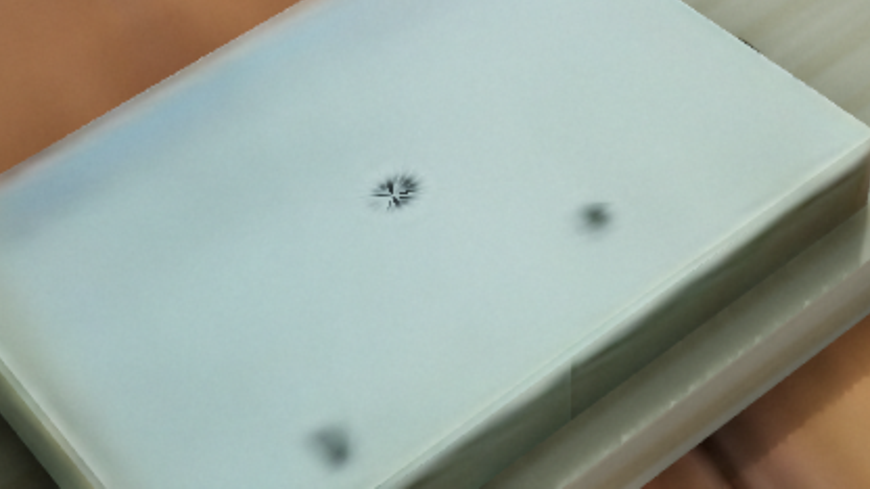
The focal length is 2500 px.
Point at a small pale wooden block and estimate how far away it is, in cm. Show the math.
Position in the image: (421, 281)
Edges: (31, 451), (740, 41)
Span in the image = sqrt((740 - 31)^2 + (451 - 41)^2) = 819 px
Real span: about 7.6 cm
Depth = focal length * real span / span in the image = 2500 * 7.6 / 819 = 23.2 cm
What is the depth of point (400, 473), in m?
0.21
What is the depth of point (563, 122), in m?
0.23
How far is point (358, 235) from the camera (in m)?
0.23
